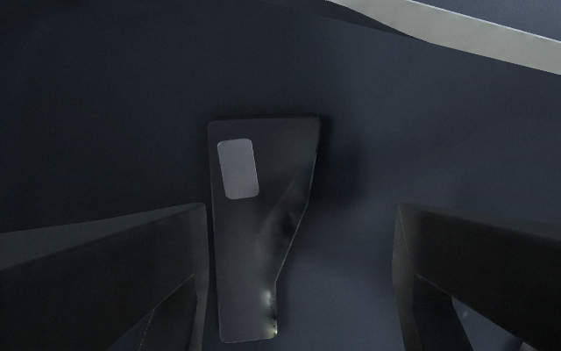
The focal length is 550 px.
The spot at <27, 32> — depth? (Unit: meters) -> 0.095
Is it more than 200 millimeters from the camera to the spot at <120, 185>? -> no
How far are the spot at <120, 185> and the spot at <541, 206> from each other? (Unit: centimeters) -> 8.4
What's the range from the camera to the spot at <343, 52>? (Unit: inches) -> 3.9
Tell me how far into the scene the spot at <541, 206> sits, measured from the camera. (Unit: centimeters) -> 11.2
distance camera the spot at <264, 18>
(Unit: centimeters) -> 9.6
